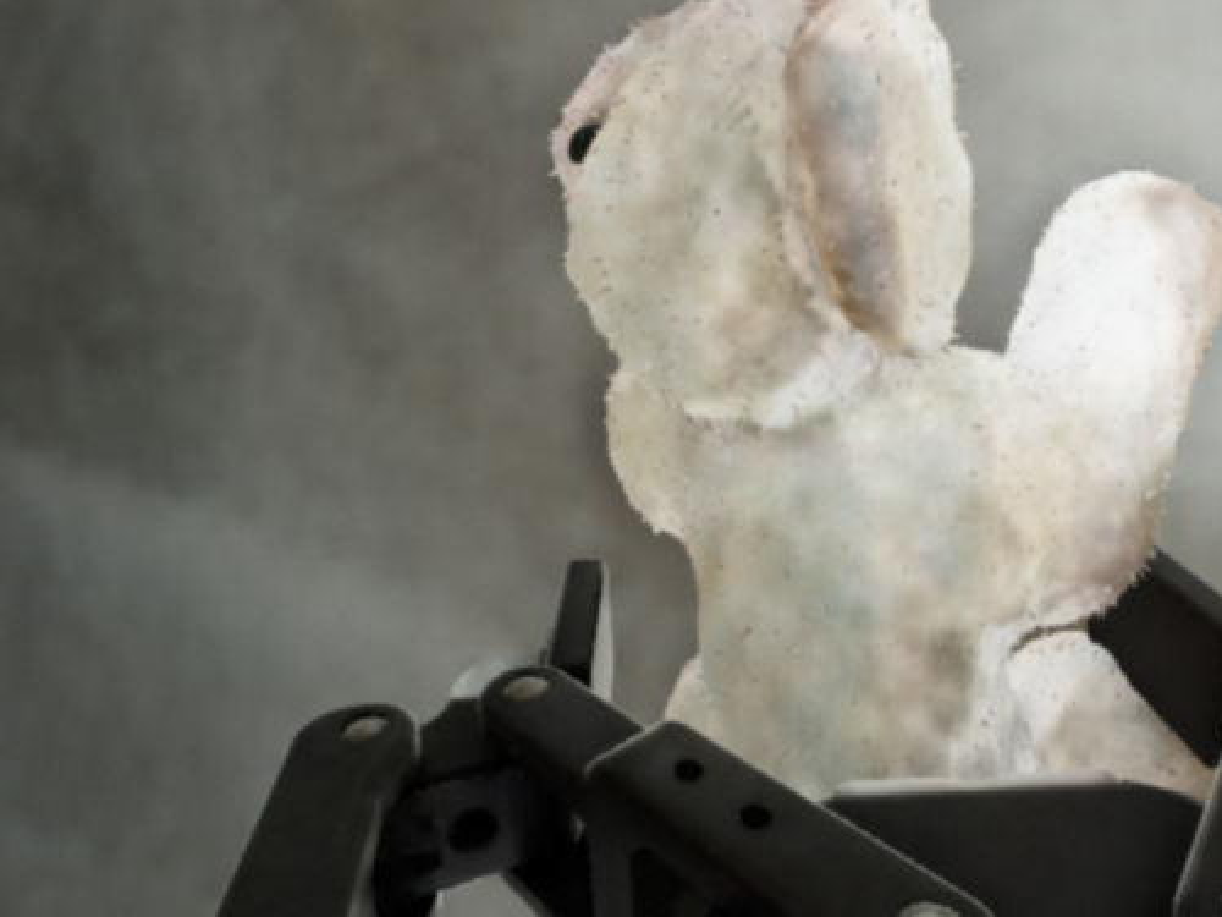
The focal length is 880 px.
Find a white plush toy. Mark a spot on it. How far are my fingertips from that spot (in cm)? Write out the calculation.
Where the fingertips would meet: pixel (836, 563), depth ~ 16.8 cm
White plush toy: pixel (756, 316), depth ~ 10.5 cm
Ahead = object depth - fingertip depth = 10.5 - 16.8 = -6.3 cm
Right of the fingertips ~ -2.1 cm
Down from the fingertips ~ -3.9 cm
Straight-line distance = sqrt(ahead**2 + right**2 + down**2) = sqrt((-6.3)**2 + (-2.1)**2 + (-3.9)**2) = 7.7 cm
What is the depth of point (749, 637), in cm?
13.4
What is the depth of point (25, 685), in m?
0.236
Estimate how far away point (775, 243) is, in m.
0.102
